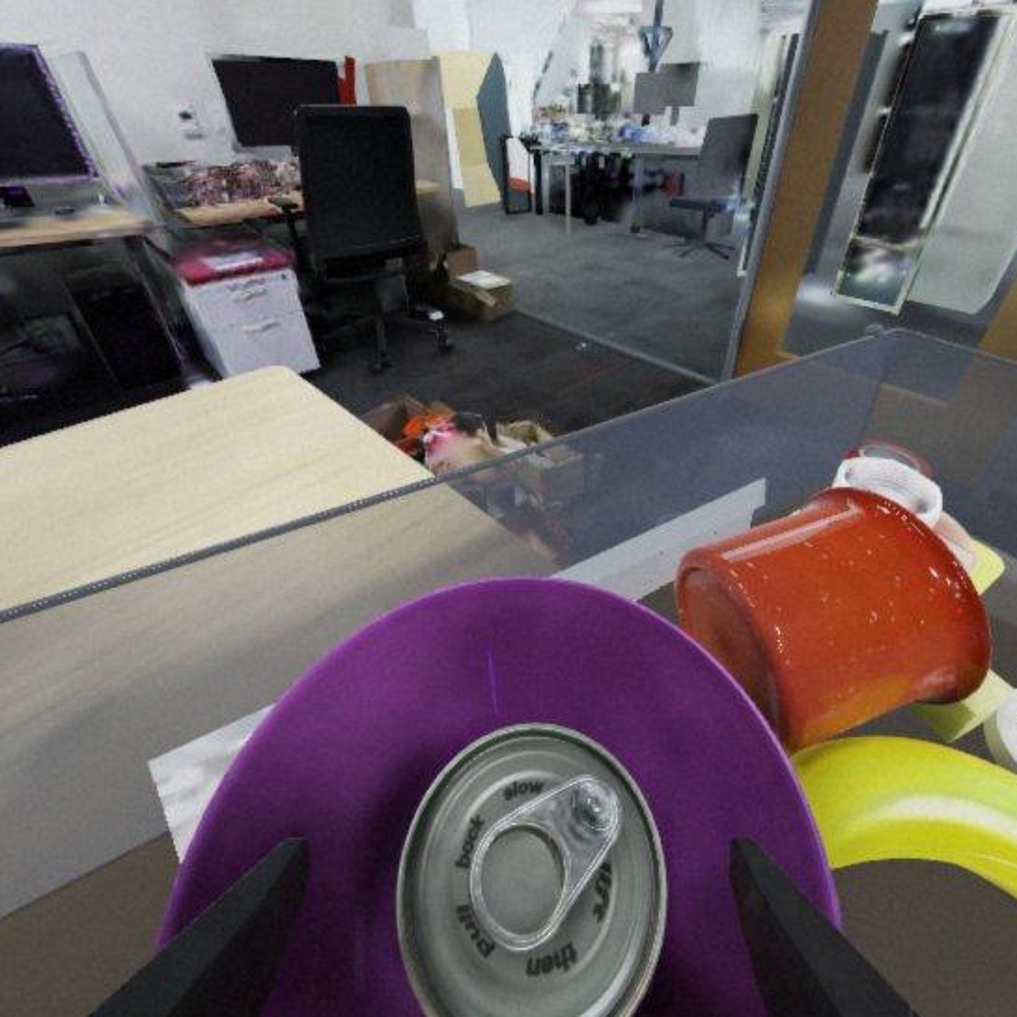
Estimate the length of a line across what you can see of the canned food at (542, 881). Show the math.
True size ≈ 5.4 cm
Edge pixels: (397, 881), (666, 881)
Size in pixels = 666 − 397 = 269 px
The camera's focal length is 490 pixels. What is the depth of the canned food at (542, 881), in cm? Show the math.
Depth = focal length × true size / size in pixels = 490 × 5.4 / 269 = 9.8 cm
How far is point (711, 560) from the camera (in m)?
0.190
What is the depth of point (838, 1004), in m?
0.068
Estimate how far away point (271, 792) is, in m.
0.145
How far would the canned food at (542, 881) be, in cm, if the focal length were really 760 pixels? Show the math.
Depth = focal length × true size / size in pixels = 760 × 5.4 / 269 = 15.3 cm
